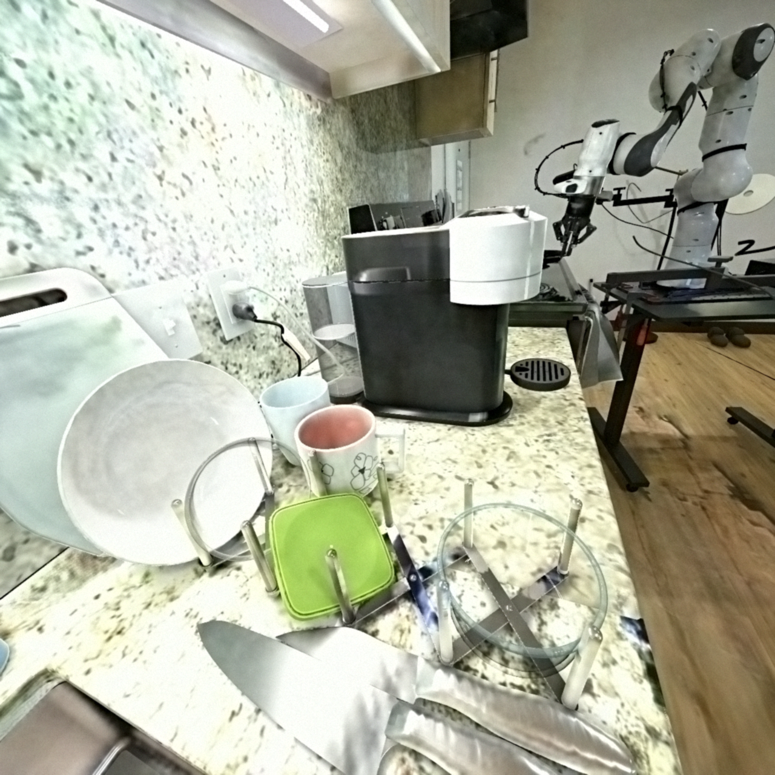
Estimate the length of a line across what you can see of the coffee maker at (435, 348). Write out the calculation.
True size ≈ 29.7 cm
Edges: (430, 422), (444, 224)
Apparent size = √((444 − 430)² + (422 − 224)²) = 198 px
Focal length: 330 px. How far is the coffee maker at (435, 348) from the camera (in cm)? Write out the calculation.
Distance = focal length × true size ÷ apparent size = 330 × 29.7 ÷ 198 = 49.5 cm
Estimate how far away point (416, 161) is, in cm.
148.1
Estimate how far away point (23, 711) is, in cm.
28.2
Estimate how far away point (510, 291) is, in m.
0.427
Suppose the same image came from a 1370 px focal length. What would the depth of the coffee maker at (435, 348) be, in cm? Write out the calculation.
Distance = focal length × true size ÷ apparent size = 1370 × 29.7 ÷ 198 = 205.5 cm
